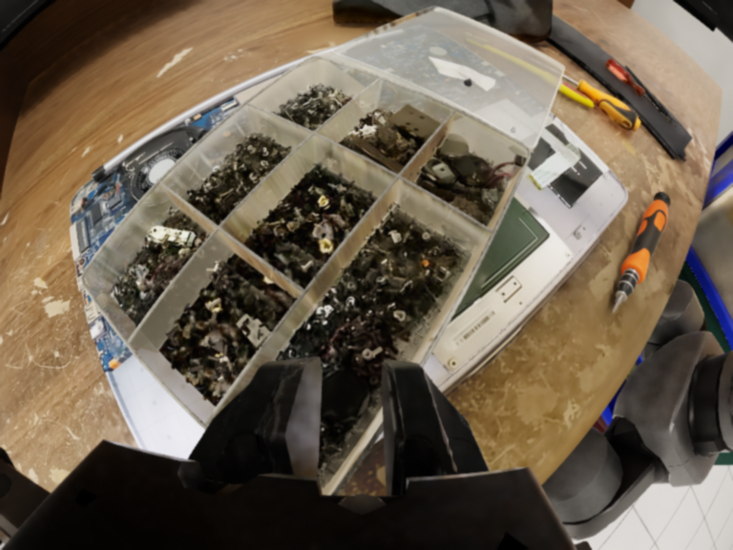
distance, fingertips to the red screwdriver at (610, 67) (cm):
44
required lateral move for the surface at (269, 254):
left
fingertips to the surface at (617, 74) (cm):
44
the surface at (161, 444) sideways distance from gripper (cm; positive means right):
-9
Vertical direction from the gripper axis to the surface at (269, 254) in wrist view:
up
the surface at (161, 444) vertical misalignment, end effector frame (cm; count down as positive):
5
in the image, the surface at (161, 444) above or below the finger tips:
below
